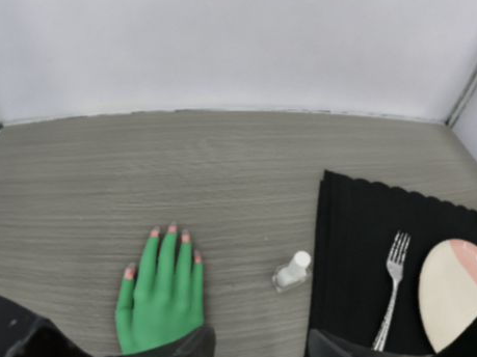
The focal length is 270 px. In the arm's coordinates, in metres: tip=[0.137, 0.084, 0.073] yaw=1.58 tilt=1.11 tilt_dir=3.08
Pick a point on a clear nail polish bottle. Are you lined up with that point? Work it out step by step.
Clear nail polish bottle: at (277, 278)
Where the gripper would land if lowered vertically: (240, 349)
Gap right in the picture ≈ 0.036 m
Gap up in the picture ≈ 0.074 m
Picture right, in the arm's axes = (cos(yaw), sin(yaw)) = (cos(1.58), sin(1.58)) = (-0.009, 1.000)
Picture up, in the arm's axes = (-sin(yaw), cos(yaw)) = (-1.000, -0.009)
Move = gap right * picture right + gap up * picture up = 0.036 * (-0.009, 1.000) + 0.074 * (-1.000, -0.009) = (-0.074, 0.035) m
Goal = tip + move = (0.137, 0.084) + (-0.074, 0.035) = (0.063, 0.119) m
Length of the move = sqrt((-0.074)^2 + 0.035^2) = 0.082 m
Lined up (within 0.02 m)? 0.082 >= 0.02, so no
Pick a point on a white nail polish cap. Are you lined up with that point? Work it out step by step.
White nail polish cap: at (297, 261)
Where the gripper would land if lowered vertically: (240, 349)
Gap right in the picture ≈ 0.046 m
Gap up in the picture ≈ 0.076 m
Picture right, in the arm's axes = (cos(yaw), sin(yaw)) = (cos(1.58), sin(1.58)) = (-0.009, 1.000)
Picture up, in the arm's axes = (-sin(yaw), cos(yaw)) = (-1.000, -0.009)
Move = gap right * picture right + gap up * picture up = 0.046 * (-0.009, 1.000) + 0.076 * (-1.000, -0.009) = (-0.076, 0.045) m
Goal = tip + move = (0.137, 0.084) + (-0.076, 0.045) = (0.061, 0.129) m
Length of the move = sqrt((-0.076)^2 + 0.045^2) = 0.088 m
Lined up (within 0.02 m)? 0.088 >= 0.02, so no
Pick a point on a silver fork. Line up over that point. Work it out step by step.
Silver fork: at (393, 271)
Where the gripper would land if lowered vertically: (240, 349)
Gap right in the picture ≈ 0.188 m
Gap up in the picture ≈ 0.084 m
Picture right, in the arm's axes = (cos(yaw), sin(yaw)) = (cos(1.58), sin(1.58)) = (-0.009, 1.000)
Picture up, in the arm's axes = (-sin(yaw), cos(yaw)) = (-1.000, -0.009)
Move = gap right * picture right + gap up * picture up = 0.188 * (-0.009, 1.000) + 0.084 * (-1.000, -0.009) = (-0.086, 0.187) m
Goal = tip + move = (0.137, 0.084) + (-0.086, 0.187) = (0.051, 0.271) m
Length of the move = sqrt((-0.086)^2 + 0.187^2) = 0.206 m
Lined up before the move (within 0.02 m)? 0.206 >= 0.02, so no
